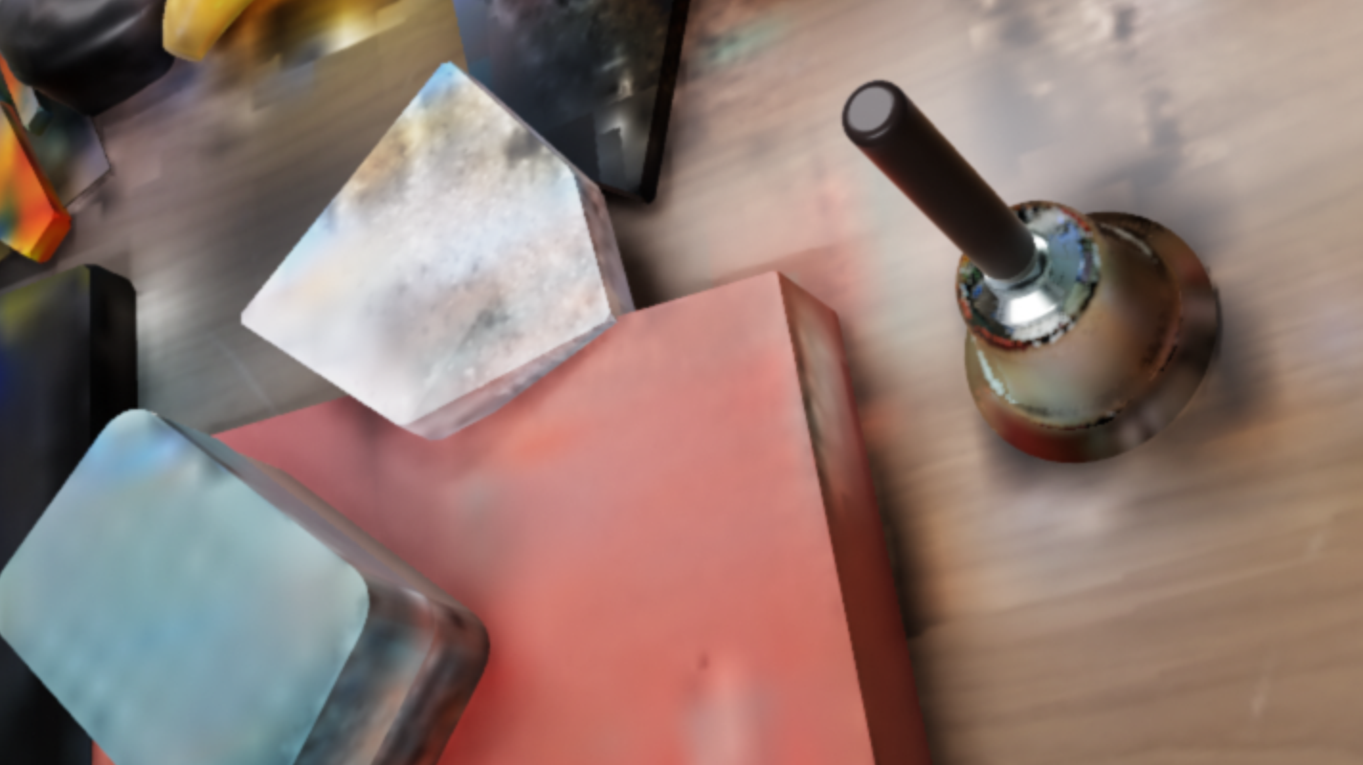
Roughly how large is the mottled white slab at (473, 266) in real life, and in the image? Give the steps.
Actual size ≈ 8.2 cm
Edge pixels: (364, 403), (562, 156)
Apparent size = √((562 − 364)² + (403 − 156)²) = 317 px
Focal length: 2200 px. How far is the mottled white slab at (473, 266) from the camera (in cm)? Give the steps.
Distance = focal length × actual size ÷ apparent size = 2200 × 8.2 ÷ 317 = 56.9 cm
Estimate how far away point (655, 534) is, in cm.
52.8
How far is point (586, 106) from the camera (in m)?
0.611
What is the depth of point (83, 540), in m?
0.552
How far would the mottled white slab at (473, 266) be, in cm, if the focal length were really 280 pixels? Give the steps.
Distance = focal length × actual size ÷ apparent size = 280 × 8.2 ÷ 317 = 7.2 cm
